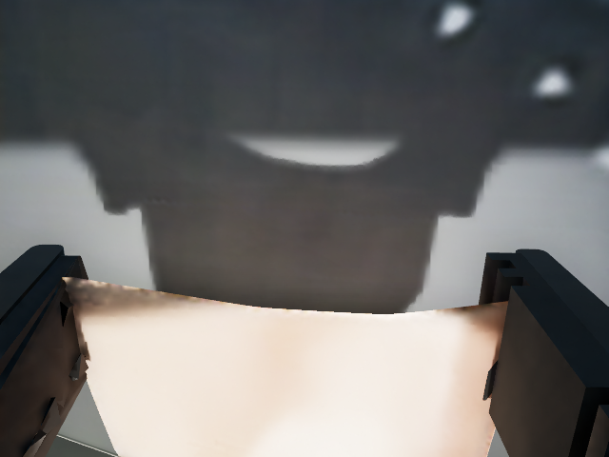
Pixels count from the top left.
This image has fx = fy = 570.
Q: Please compute the straight-line distance between the spot at 124,209 and the spot at 329,333.
A: 4.3 cm B: 2.6 cm
A: A: 4.3 cm
Q: how far away is the spot at 5,289 from the spot at 277,297
A: 2.7 cm B: 5.1 cm
A: B: 5.1 cm
Q: Check the photo: how much farther is the spot at 277,297 than the spot at 329,333? Measure in centimeters.
A: 3.1 cm
Q: The spot at 5,289 is less than 7 cm from camera, true?
A: No B: Yes
A: B: Yes
